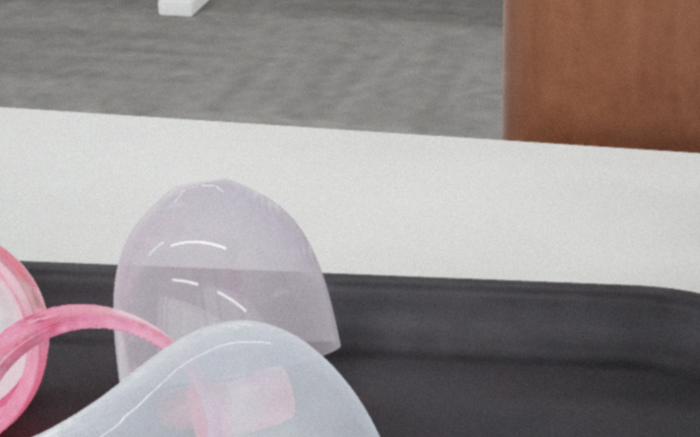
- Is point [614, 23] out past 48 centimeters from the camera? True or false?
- True.
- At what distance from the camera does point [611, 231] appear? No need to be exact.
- ~61 centimeters.
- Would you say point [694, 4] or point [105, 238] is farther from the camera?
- Point [694, 4].
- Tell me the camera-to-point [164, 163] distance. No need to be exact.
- ~68 centimeters.
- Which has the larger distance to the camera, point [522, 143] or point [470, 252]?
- Point [522, 143].
